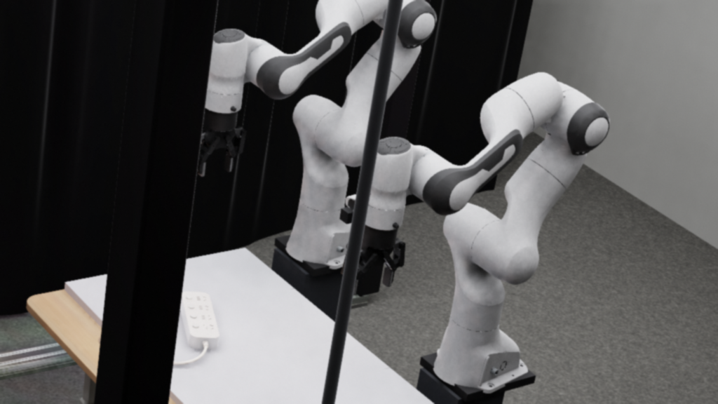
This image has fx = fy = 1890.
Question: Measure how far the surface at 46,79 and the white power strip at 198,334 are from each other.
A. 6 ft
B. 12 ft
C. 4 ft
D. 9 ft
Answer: C

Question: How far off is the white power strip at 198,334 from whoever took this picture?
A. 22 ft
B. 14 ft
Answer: B

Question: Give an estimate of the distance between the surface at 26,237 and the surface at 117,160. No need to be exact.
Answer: 1 ft.

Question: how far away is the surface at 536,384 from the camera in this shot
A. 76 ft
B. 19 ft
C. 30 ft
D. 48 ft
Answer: B

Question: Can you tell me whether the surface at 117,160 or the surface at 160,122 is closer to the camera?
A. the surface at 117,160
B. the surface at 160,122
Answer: B

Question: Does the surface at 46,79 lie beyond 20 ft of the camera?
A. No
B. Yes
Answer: A

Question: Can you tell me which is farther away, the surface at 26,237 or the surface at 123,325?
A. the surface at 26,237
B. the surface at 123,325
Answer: A

